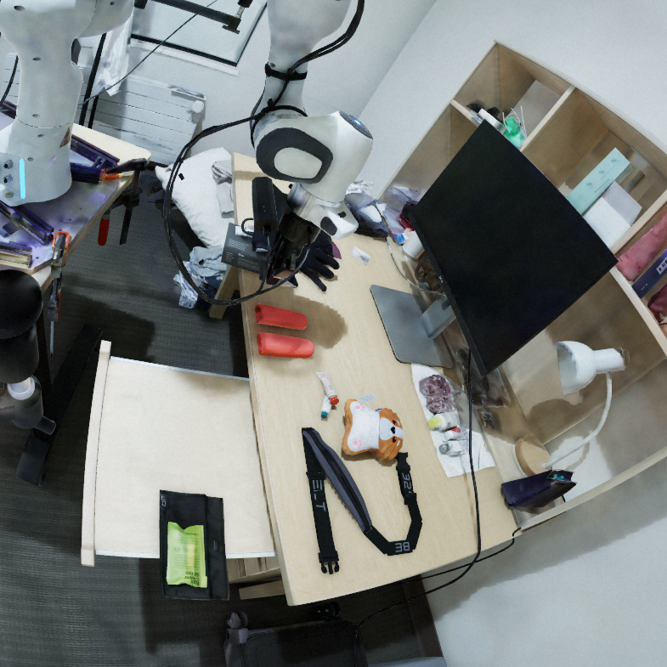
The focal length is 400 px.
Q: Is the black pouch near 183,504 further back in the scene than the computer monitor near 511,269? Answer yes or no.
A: No.
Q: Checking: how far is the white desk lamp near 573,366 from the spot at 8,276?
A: About 901mm apart.
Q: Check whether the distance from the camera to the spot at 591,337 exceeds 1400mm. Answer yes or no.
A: No.
